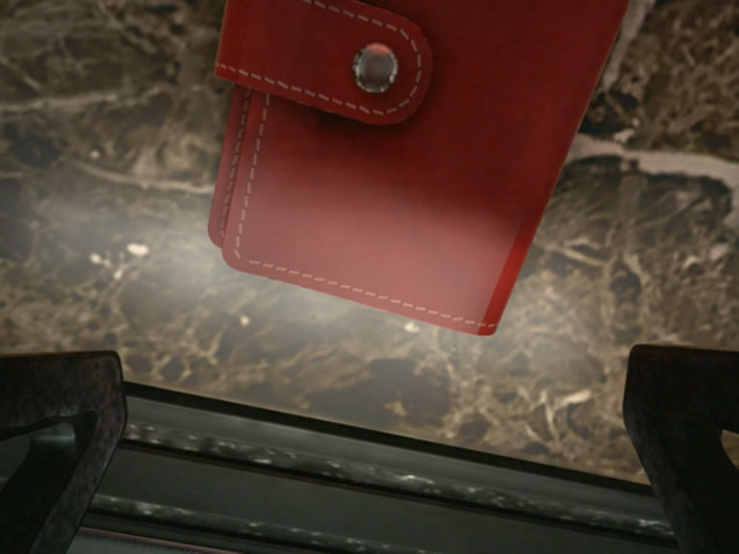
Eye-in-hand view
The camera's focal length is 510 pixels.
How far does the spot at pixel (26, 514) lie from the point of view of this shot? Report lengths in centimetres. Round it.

7 cm.

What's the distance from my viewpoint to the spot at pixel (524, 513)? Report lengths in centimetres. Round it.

17 cm.

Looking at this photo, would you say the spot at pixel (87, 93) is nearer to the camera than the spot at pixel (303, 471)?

Yes.

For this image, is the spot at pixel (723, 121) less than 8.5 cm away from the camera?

No.

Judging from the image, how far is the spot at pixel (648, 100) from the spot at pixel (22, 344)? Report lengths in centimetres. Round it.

18 cm.

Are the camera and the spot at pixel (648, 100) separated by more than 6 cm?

Yes.

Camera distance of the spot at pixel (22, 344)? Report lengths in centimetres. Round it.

14 cm.

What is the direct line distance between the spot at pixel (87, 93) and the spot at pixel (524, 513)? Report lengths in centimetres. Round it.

18 cm.

